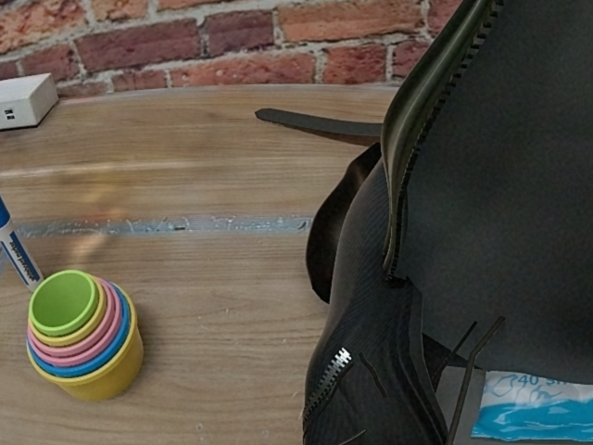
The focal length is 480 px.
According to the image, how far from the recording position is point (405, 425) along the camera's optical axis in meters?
0.20

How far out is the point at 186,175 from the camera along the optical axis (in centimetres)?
49.3

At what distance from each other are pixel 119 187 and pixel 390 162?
0.38 m

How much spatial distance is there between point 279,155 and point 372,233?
0.27 m

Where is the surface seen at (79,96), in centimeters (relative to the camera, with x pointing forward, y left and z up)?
(63.9, 31.5, 18.4)

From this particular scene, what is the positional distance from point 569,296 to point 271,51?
1.677 feet

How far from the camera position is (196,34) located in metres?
0.59

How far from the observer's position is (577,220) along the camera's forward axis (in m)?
0.16

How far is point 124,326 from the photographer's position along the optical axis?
0.30 meters

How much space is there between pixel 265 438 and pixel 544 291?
0.20 m

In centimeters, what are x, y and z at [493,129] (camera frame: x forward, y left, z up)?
(14.8, -6.4, 3.2)

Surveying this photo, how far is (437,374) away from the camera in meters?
0.22

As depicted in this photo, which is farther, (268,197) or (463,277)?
(268,197)

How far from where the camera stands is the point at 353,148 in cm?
52.1

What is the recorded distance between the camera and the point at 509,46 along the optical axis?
0.397 feet

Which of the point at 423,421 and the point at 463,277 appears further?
the point at 463,277

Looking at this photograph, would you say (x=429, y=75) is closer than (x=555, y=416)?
Yes
